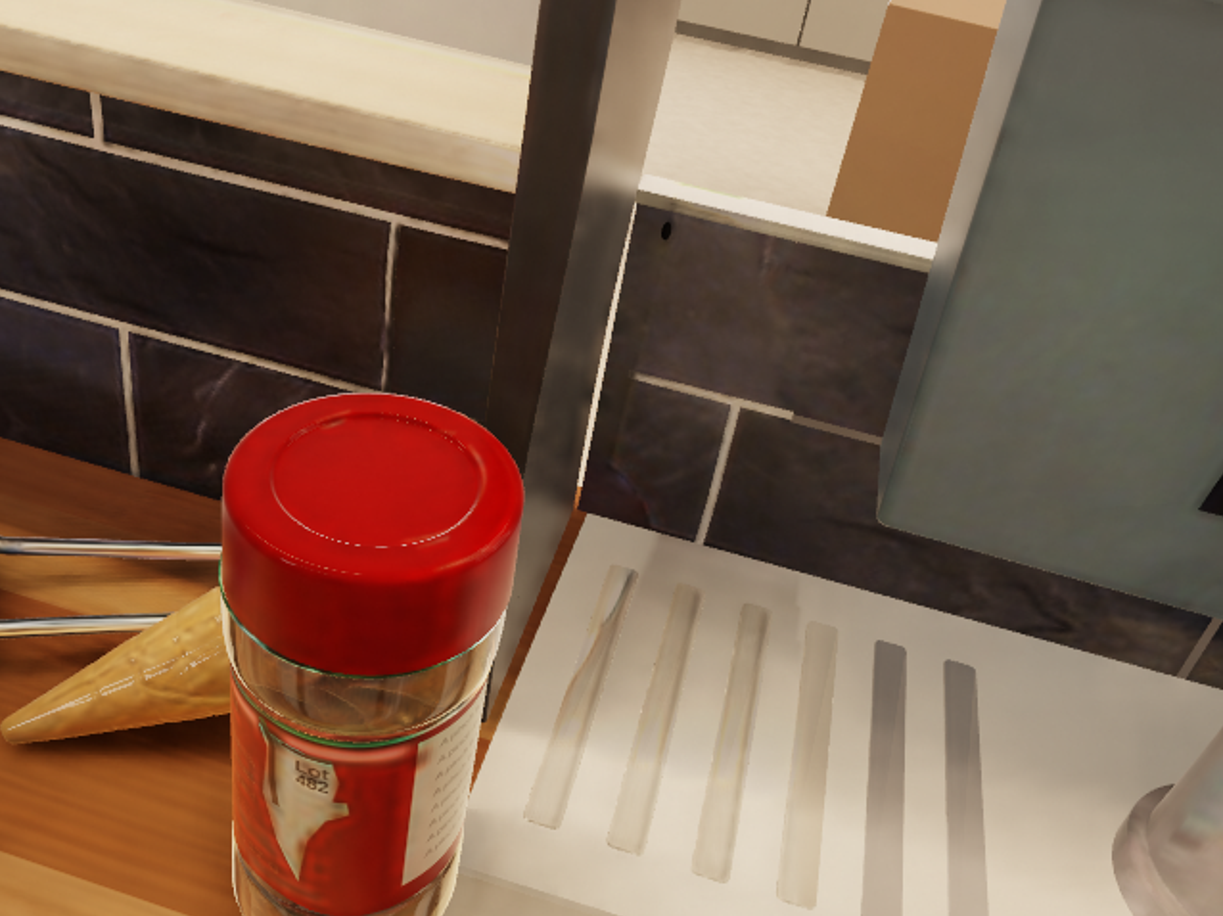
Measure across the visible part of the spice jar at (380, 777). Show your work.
Physical size ~ 4.1 cm
Endpoints: (232, 750), (469, 794)
Size in pixels = sqrt((469 - 232)**2 + (794 - 750)**2) = 241 px
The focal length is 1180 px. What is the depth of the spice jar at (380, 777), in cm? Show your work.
Distance from the camera = focal length * physical size / size in pixels = 1180 * 4.1 / 241 = 20.1 cm
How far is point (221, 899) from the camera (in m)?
0.222
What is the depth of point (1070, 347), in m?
0.223
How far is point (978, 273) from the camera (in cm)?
21.8
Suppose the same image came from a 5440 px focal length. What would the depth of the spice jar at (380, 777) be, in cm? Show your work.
Distance from the camera = focal length * physical size / size in pixels = 5440 * 4.1 / 241 = 92.5 cm
